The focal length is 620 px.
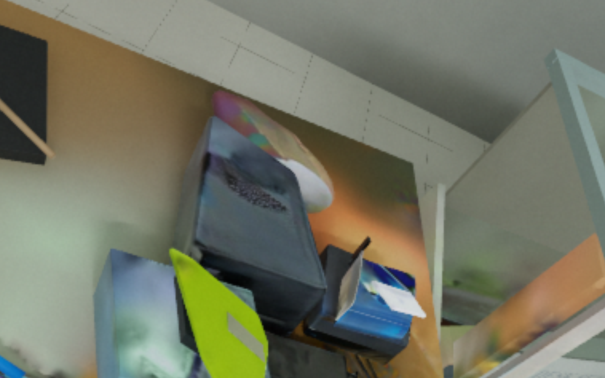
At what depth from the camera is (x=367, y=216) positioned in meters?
1.080

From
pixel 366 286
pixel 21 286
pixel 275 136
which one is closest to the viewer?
pixel 21 286

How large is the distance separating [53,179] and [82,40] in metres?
0.305

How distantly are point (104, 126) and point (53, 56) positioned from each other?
154 mm

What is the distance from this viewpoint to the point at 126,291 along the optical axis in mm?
670

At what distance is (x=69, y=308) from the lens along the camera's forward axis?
0.748m

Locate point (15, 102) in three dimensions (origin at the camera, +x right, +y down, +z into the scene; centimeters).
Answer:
(-39.4, -11.7, 88.2)

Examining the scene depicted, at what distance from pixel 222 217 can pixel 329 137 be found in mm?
447

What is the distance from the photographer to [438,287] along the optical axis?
106.2 cm

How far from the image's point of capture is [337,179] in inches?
43.62

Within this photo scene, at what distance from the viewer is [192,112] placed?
1.058m

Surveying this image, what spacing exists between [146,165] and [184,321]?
357mm

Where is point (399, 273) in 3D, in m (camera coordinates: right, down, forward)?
(0.141, 0.123, 0.888)

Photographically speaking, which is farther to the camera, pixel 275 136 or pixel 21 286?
pixel 275 136

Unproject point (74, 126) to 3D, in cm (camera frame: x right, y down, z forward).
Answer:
(-33.3, -9.0, 93.2)

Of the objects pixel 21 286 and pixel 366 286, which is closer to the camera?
pixel 21 286

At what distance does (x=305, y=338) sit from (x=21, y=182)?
0.432 m

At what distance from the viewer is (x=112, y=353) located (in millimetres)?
643

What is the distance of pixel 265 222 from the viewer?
0.797m

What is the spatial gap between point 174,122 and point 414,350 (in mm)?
526

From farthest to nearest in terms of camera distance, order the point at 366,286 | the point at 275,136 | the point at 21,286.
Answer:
the point at 275,136
the point at 366,286
the point at 21,286

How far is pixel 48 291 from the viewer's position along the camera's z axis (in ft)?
2.467
